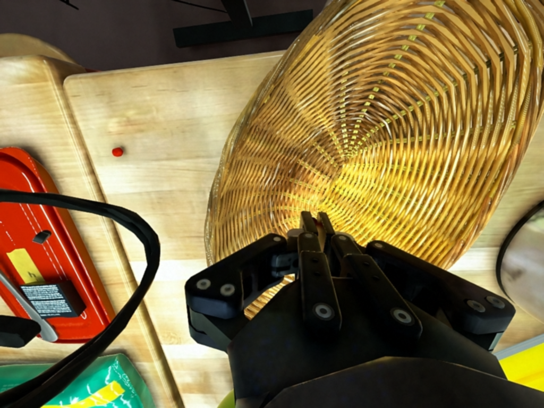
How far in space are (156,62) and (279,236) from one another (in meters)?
1.236

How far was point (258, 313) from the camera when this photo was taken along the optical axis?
78 millimetres

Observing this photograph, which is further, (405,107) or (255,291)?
(405,107)

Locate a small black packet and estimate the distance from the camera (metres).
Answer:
(51, 292), 0.221 metres

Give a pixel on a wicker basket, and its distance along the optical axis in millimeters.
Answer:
(483, 147), 128 millimeters

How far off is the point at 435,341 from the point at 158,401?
434 mm

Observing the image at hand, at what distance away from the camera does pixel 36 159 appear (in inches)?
7.86

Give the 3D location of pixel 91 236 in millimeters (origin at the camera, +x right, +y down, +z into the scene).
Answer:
(-190, 34, 228)

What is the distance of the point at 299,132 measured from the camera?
0.161 m

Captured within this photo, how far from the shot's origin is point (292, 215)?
0.670 feet

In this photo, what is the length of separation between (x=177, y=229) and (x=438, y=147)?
231 millimetres

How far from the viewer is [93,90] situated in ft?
0.578

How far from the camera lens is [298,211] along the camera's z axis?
0.658 feet

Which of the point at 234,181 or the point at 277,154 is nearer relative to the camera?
the point at 234,181

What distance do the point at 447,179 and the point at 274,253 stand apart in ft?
0.432

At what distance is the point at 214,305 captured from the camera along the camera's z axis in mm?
78

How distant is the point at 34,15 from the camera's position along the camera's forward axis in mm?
960

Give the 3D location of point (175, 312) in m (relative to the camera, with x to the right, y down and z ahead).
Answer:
(-0.117, 0.131, 0.262)

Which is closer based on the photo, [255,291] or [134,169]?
[255,291]
